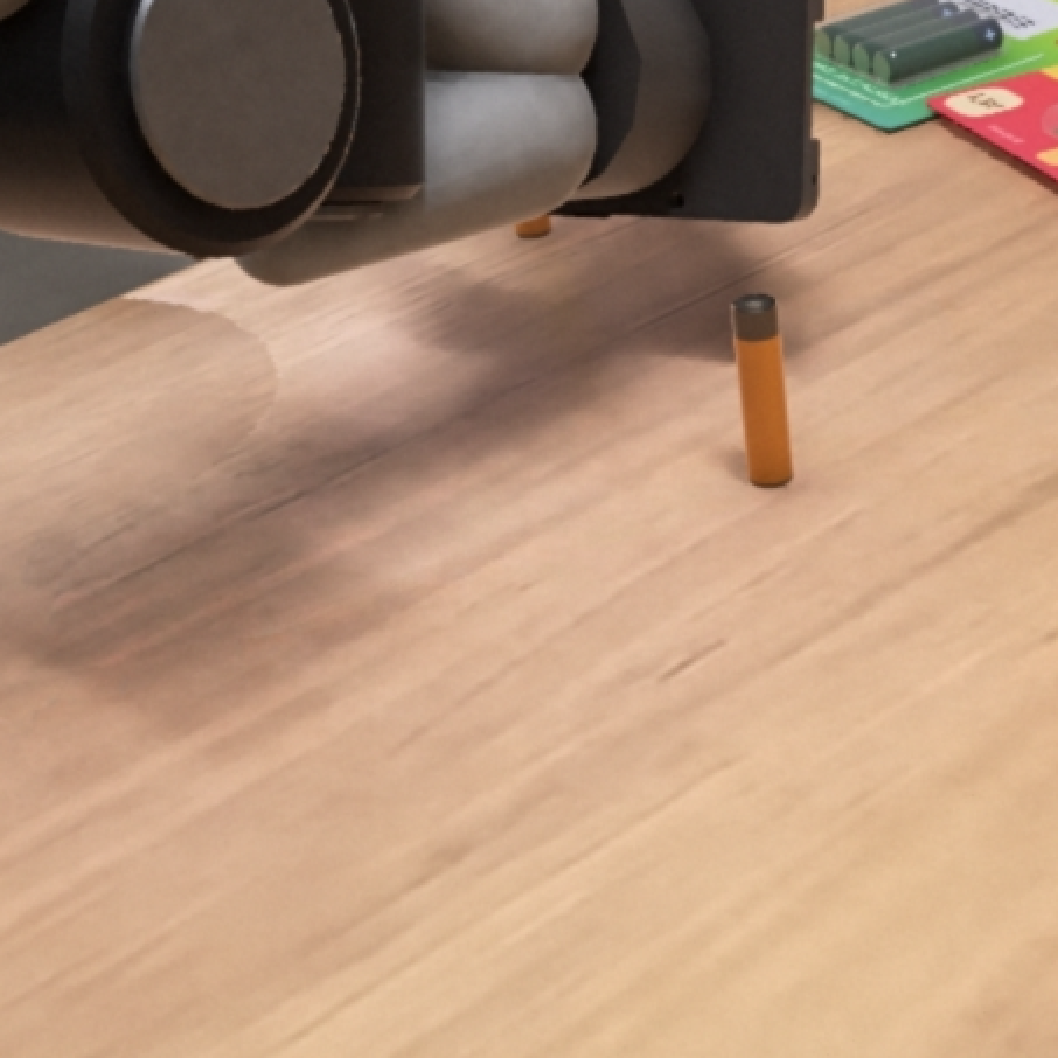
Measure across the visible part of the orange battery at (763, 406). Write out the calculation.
Physical size ≈ 4.5 cm
Endpoints: (753, 294), (771, 487)
Size in pixels = sqrt((771 - 753)^2 + (487 - 294)^2) = 194 px
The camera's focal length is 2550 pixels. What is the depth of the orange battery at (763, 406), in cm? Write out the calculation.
Depth = focal length * physical size / size in pixels = 2550 * 4.5 / 194 = 59.1 cm
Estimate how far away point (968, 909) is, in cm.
44.2
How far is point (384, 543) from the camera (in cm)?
56.3
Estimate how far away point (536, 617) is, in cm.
53.3
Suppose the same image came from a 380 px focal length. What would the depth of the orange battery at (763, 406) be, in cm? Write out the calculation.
Depth = focal length * physical size / size in pixels = 380 * 4.5 / 194 = 8.8 cm
